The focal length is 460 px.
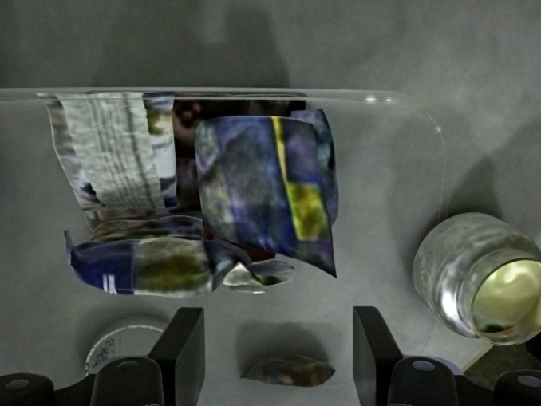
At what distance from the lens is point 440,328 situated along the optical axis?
0.35 meters

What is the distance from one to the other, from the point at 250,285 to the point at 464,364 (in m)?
0.24

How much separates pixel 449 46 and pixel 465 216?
4.40 inches

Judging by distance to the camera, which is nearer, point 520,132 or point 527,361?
point 520,132

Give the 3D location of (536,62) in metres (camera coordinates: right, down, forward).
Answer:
(0.176, -0.093, 0.300)

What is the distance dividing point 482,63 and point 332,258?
182 millimetres

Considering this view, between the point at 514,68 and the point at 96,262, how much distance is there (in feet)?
0.92

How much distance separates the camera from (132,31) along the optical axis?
0.847 ft

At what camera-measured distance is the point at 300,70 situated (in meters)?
0.28

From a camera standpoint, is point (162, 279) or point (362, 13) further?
point (362, 13)

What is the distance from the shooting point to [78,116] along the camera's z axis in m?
0.17

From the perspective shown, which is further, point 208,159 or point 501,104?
point 501,104

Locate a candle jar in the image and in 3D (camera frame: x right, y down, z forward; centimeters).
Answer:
[502, 269], at (14.5, 4.1, 28.5)

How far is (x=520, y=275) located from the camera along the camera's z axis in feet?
0.94

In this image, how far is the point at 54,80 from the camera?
0.26 metres

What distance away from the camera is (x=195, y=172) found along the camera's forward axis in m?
0.27

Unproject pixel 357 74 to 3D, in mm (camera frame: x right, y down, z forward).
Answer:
(54, -80, 284)

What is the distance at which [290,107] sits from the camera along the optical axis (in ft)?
0.85
